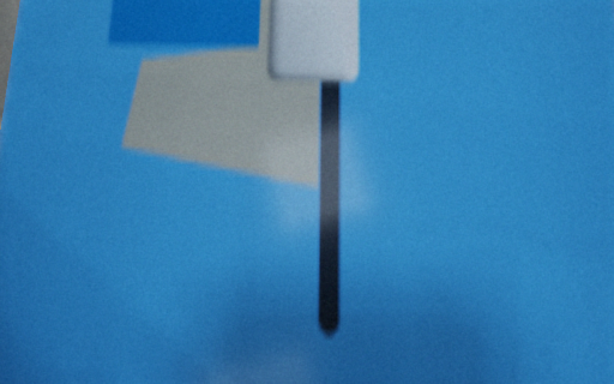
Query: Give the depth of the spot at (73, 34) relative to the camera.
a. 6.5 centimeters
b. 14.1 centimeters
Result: a
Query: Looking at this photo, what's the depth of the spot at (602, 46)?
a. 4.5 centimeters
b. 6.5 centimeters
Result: b
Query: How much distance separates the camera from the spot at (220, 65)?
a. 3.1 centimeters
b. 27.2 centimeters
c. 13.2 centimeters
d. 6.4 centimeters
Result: d
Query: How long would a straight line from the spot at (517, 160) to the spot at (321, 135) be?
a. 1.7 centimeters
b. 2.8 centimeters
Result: a
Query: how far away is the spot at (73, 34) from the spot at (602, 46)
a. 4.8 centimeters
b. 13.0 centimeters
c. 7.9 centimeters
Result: a
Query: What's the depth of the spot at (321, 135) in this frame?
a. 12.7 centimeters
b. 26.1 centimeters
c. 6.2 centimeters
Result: c
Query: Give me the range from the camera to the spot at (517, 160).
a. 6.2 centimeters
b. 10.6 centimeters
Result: a
